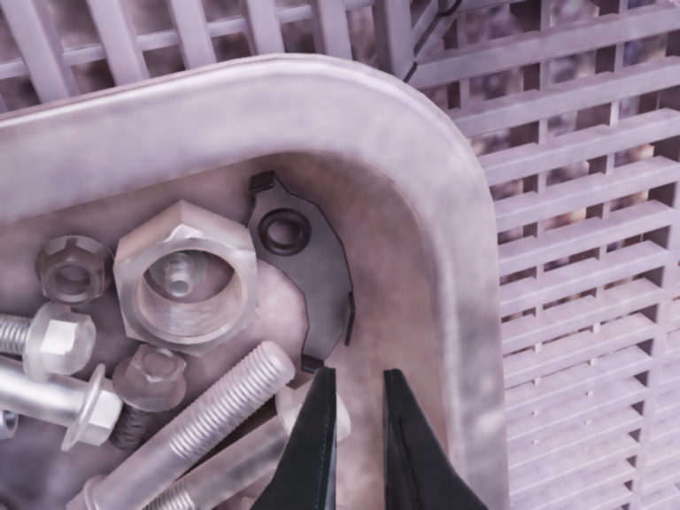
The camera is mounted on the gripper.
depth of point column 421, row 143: 7.7 cm
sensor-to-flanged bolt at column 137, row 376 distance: 10.3 cm
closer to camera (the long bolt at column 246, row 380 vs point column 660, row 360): The long bolt at column 246, row 380
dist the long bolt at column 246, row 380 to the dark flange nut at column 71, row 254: 4.3 cm
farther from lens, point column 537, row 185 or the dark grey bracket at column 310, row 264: Point column 537, row 185
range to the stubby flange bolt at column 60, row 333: 9.5 cm
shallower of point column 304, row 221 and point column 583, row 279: Point column 304, row 221
